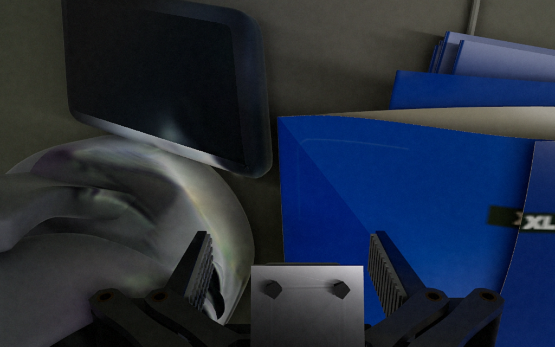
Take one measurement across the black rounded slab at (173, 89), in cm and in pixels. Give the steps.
Actual size ~ 15.9 cm
Opposite edges: (66, 89), (267, 89)
Apparent size = 267 - 66 = 201 px
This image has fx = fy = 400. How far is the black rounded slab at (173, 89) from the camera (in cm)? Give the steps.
Depth = focal length * actual size / apparent size = 400 * 15.9 / 201 = 31.6 cm
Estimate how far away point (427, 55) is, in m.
0.287
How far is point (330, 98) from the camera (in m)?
0.311
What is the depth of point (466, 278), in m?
0.233
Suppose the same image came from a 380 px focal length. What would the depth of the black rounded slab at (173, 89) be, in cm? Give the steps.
Depth = focal length * actual size / apparent size = 380 * 15.9 / 201 = 30.1 cm
